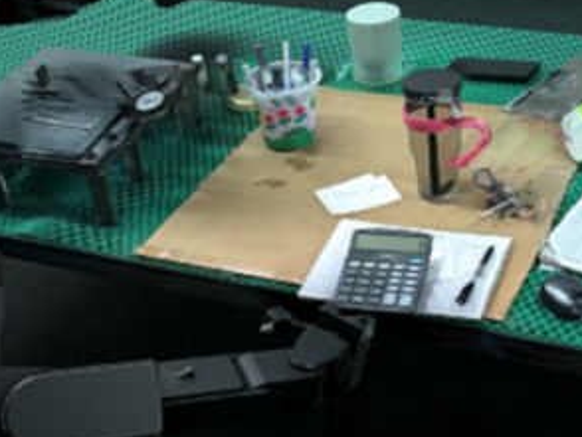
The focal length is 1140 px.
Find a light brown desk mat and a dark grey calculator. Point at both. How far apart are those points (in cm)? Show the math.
Light brown desk mat: pixel (262, 240), depth ≈ 175.1 cm
Dark grey calculator: pixel (388, 273), depth ≈ 160.2 cm
Offset across the image ≈ 19.8 cm
Depth offset = 175.1 - 160.2 = 14.9 cm
Straight-line distance = sqrt(offset across the image^2 + depth offset^2) = sqrt(19.8^2 + 14.9^2) = 24.8 cm
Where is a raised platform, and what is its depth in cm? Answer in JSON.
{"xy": [72, 89], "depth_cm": 196.2}
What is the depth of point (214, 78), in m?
2.291
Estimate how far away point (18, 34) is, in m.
2.568
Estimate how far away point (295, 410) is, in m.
1.385
